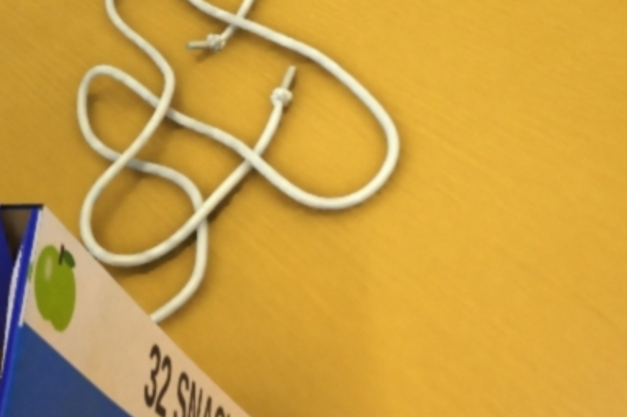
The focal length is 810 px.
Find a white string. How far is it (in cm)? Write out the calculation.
Location: (284, 97)
Endpoints: (80, 236), (292, 39)
Size in the image = √((292 − 80)² + (236 − 39)²) = 289 px
Actual size ≈ 17.0 cm
Distance from the camera = focal length × actual size / size in the image = 810 × 17.0 / 289 = 47.6 cm
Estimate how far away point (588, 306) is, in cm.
35.0
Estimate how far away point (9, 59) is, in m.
0.59
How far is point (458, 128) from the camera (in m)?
0.42
